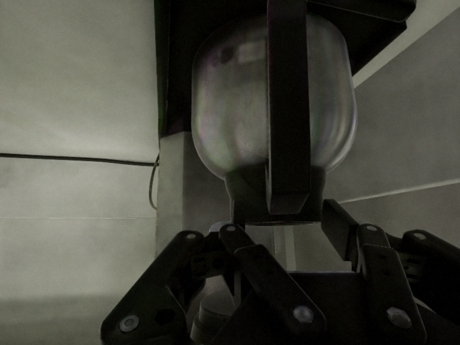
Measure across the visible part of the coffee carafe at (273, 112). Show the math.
Physical size ≈ 14.2 cm
Opposite edges: (191, 112), (357, 112)
Size in pixels = 357 − 191 = 166 px
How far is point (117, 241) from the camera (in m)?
0.628
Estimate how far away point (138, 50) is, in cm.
26.7
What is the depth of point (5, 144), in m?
0.530
